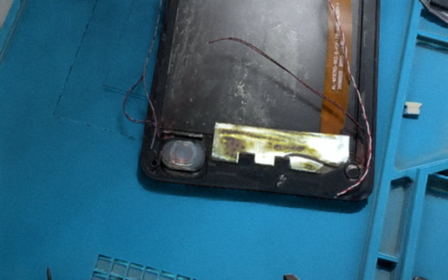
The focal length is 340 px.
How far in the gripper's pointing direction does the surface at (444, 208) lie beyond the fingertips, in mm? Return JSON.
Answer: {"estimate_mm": 64}
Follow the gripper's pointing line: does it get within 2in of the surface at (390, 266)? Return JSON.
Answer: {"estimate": false}
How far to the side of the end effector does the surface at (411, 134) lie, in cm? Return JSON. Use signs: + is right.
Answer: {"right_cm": 10.1}
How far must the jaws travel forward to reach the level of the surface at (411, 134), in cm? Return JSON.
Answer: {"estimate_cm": 8.4}
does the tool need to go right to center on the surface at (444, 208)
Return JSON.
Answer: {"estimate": true}
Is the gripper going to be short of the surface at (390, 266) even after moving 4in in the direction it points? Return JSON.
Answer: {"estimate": false}
